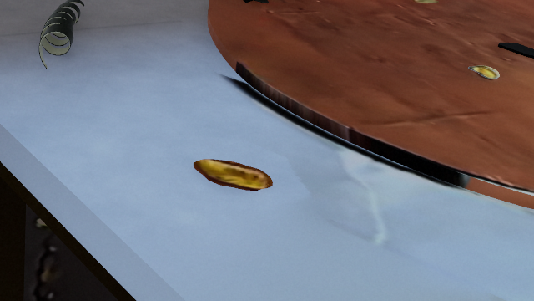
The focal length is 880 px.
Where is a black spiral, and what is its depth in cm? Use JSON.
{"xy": [65, 25], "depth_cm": 50.6}
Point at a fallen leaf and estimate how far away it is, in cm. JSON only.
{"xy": [224, 177], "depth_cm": 39.9}
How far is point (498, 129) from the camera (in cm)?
47.9
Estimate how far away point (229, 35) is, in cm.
55.5
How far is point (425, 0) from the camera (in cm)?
69.4
